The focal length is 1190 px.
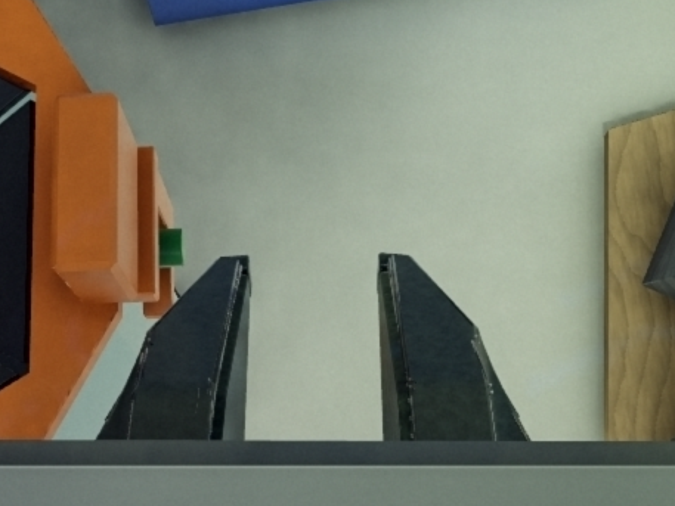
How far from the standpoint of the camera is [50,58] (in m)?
0.189

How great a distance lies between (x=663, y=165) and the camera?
1.028 feet

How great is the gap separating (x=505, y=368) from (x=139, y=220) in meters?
0.147

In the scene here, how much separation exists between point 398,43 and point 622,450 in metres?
0.306

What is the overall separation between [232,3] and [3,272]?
0.519ft

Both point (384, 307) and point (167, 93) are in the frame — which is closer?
point (384, 307)

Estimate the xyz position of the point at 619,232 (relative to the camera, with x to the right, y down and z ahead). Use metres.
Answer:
(0.073, -0.005, 0.308)

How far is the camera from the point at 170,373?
0.110m

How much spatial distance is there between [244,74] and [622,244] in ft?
0.364

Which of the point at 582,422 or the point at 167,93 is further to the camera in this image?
the point at 167,93

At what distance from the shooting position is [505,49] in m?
0.327

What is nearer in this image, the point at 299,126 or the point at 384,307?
the point at 384,307

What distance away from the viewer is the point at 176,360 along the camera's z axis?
0.113m

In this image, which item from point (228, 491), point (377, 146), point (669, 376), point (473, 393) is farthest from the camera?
point (377, 146)

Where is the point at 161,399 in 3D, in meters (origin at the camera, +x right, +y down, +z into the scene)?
(-0.016, 0.013, 0.107)

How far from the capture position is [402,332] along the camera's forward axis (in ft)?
0.387

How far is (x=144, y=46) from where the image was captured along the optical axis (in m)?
0.326

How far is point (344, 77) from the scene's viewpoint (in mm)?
325

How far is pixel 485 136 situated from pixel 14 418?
180 mm

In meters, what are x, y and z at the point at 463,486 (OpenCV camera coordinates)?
(0.002, 0.004, 0.019)

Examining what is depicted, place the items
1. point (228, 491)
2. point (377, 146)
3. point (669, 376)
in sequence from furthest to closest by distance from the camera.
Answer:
point (377, 146)
point (669, 376)
point (228, 491)

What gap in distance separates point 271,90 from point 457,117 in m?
0.051

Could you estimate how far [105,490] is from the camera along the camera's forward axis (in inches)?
0.73
